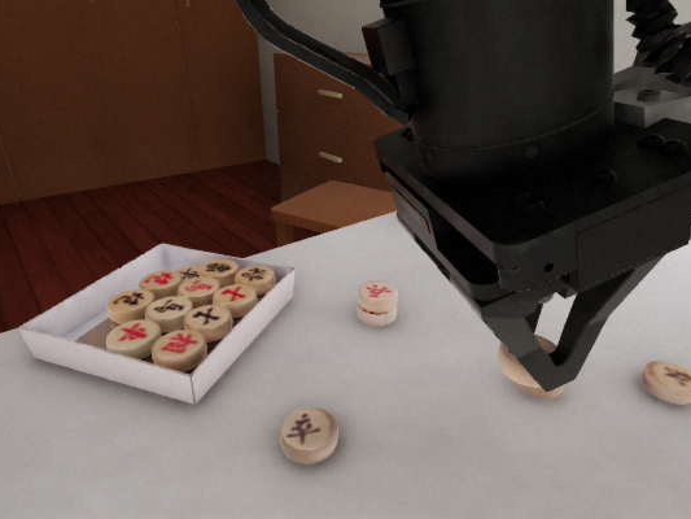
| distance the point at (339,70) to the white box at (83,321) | 25 cm |
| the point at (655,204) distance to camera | 10 cm |
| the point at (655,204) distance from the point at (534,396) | 17 cm |
